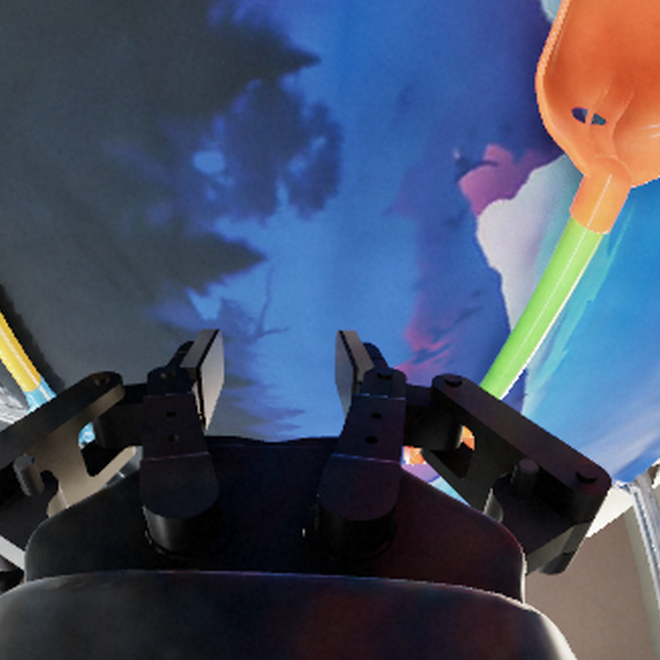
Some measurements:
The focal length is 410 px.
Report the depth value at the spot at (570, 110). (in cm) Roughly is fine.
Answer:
14 centimeters
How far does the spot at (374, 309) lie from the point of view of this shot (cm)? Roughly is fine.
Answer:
23 centimeters
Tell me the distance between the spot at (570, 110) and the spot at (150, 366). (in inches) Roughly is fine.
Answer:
11 inches
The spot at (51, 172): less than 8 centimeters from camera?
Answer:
nope
